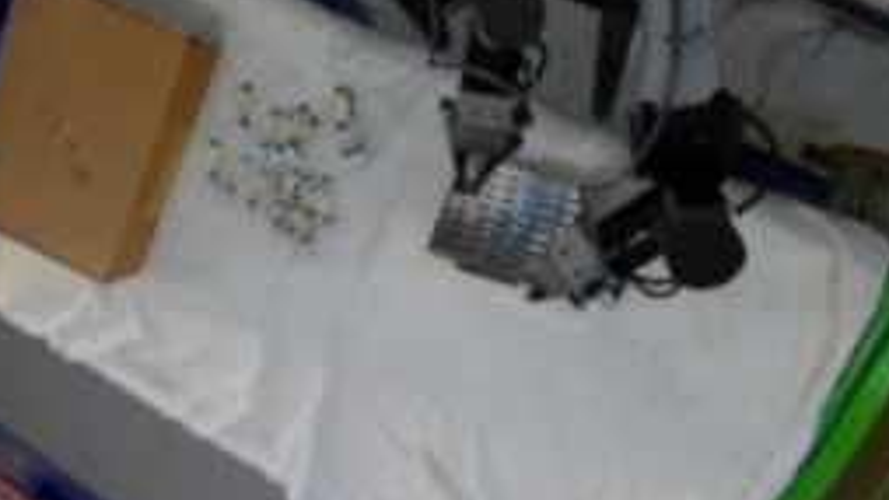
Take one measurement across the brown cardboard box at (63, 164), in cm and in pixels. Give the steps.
Physical span ≈ 36.5 cm
Endpoints: (32, 251), (123, 3)
Span in pixels = √((123 - 32)² + (251 - 3)²) = 264 px
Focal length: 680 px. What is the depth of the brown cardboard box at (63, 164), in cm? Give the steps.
Distance = focal length · physical span / span in pixels = 680 · 36.5 / 264 = 94.0 cm
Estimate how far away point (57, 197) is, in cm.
93.2
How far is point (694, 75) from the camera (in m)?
0.506
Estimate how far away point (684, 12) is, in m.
0.475
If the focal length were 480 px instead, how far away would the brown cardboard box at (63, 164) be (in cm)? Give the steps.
Distance = focal length · physical span / span in pixels = 480 · 36.5 / 264 = 66.4 cm
